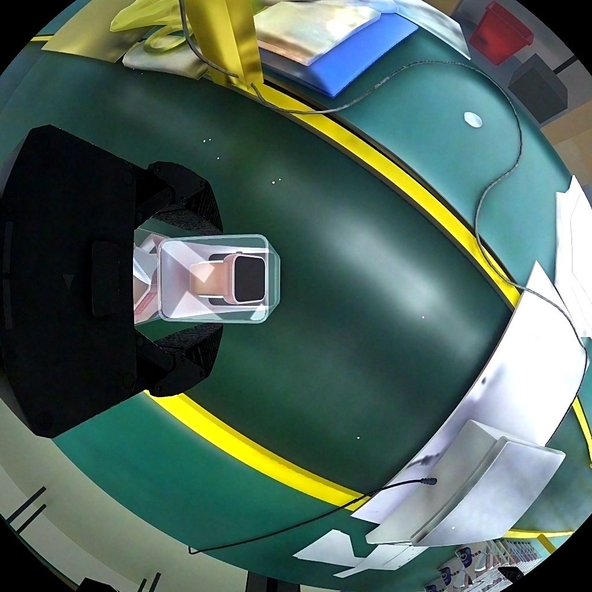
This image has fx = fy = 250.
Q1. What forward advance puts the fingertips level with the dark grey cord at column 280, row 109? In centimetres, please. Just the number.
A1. 9.2

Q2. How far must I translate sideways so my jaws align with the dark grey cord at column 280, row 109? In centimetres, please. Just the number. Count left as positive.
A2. -2.7

